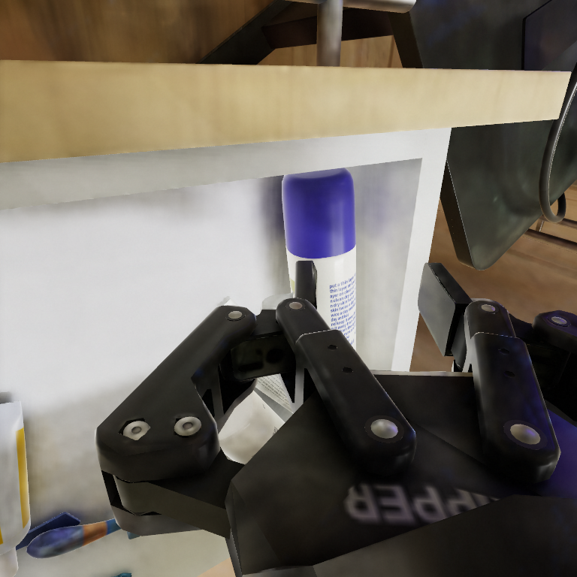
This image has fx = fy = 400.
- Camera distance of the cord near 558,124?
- 236 mm
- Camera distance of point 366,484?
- 71 mm
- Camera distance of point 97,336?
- 190 mm
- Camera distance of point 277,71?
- 97 mm
